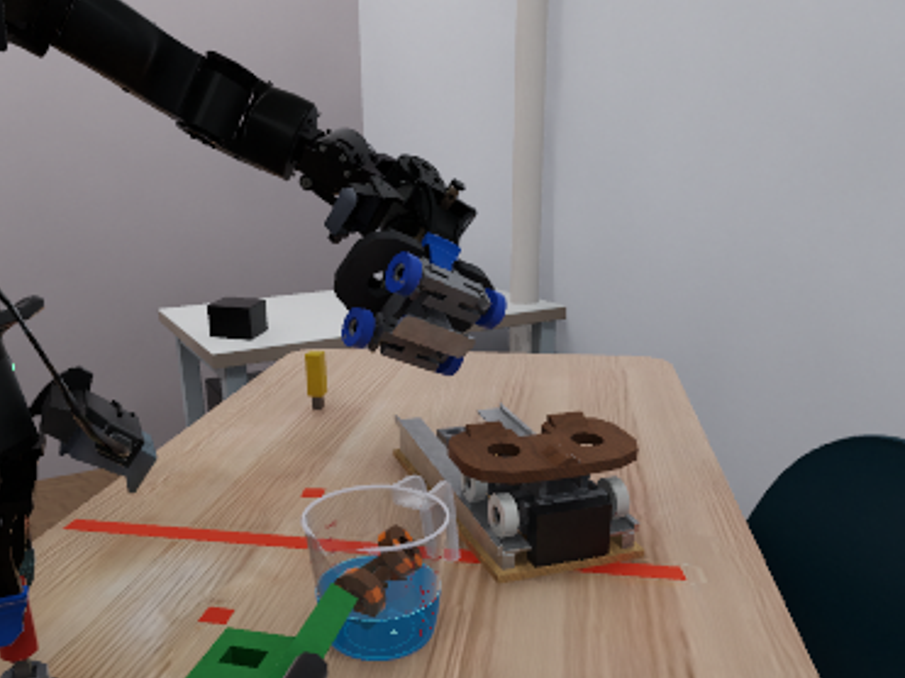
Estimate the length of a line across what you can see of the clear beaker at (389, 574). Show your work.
True size ≈ 11.3 cm
Edge pixels: (372, 485), (405, 655)
Apparent size = √((405 - 372)² + (655 - 485)²) = 173 px
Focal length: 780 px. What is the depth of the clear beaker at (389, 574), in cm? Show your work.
Depth = focal length × true size / apparent size = 780 × 11.3 / 173 = 50.9 cm
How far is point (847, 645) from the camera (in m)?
0.59
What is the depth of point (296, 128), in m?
0.77
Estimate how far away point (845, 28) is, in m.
1.27
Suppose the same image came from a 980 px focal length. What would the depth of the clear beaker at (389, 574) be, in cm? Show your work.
Depth = focal length × true size / apparent size = 980 × 11.3 / 173 = 64.0 cm
